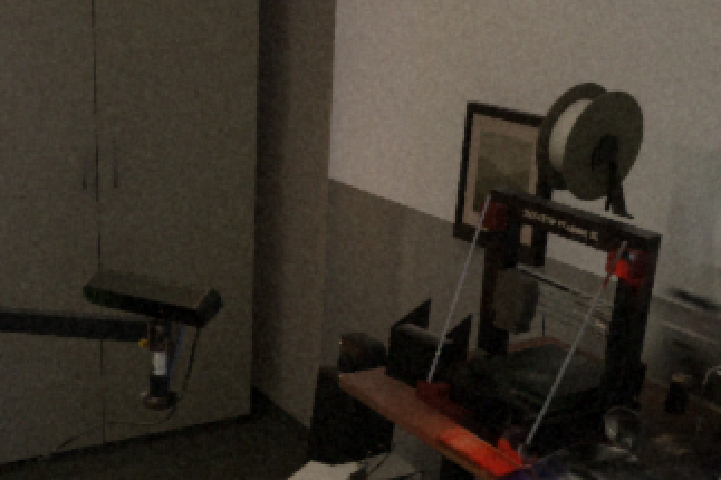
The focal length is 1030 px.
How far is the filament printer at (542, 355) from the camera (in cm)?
188.8
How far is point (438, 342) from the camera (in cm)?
212.2
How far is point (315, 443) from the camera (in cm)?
265.1
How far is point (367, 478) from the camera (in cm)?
243.6
